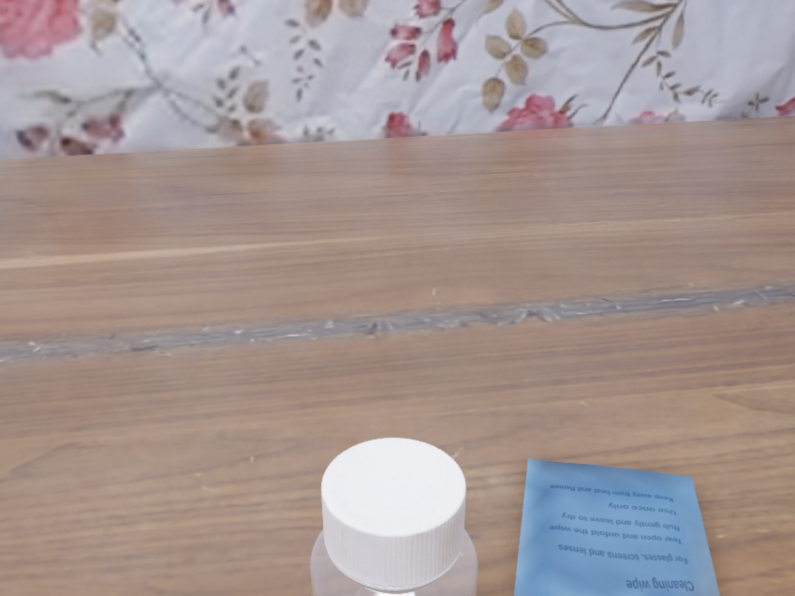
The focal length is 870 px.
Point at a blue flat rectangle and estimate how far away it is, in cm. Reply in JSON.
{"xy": [590, 584], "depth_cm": 29.1}
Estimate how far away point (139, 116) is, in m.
0.649
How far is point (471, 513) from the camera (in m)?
0.326
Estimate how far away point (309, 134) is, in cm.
67.2
